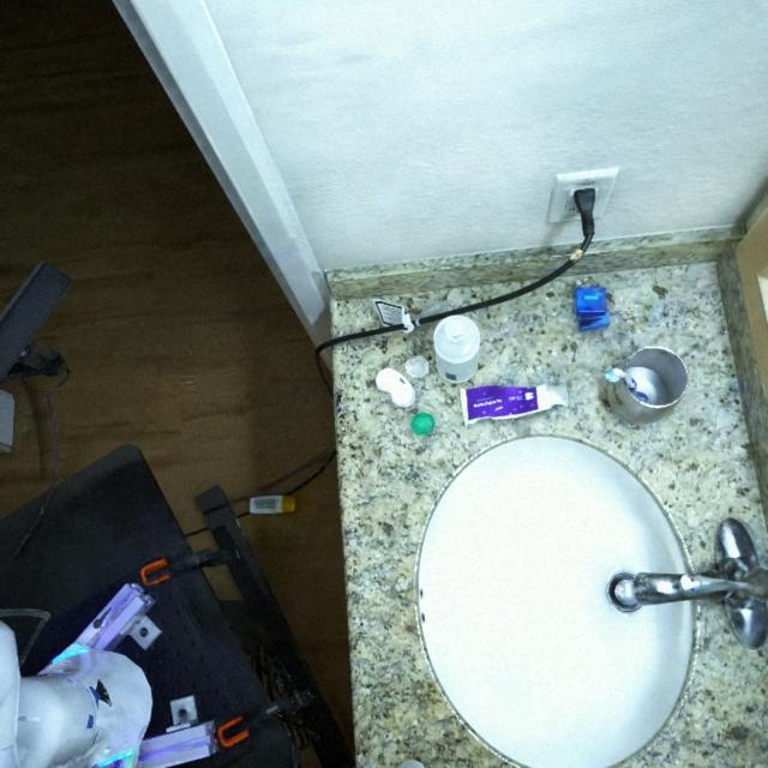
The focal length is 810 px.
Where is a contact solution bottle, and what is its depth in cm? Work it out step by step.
Location: (462, 357)
Edges: (434, 349), (478, 349)
Size in pixels = 478 - 434 = 44 px
Physical size ≈ 5.5 cm
Distance from the camera = focal length × physical size / size in pixels = 810 × 5.5 / 44 = 101.2 cm
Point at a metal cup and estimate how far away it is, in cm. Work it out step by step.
Location: (663, 376)
Edges: (620, 365), (676, 406)
Size in pixels = √((676 - 620)² + (406 - 365)²) = 69 px
Physical size ≈ 8.3 cm
Distance from the camera = focal length × physical size / size in pixels = 810 × 8.3 / 69 = 97.4 cm
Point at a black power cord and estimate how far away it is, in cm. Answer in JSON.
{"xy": [582, 204], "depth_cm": 92.4}
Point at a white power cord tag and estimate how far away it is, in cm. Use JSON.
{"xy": [397, 317], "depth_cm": 108.8}
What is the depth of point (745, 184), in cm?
96.1
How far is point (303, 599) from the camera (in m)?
1.884
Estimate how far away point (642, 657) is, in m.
1.150
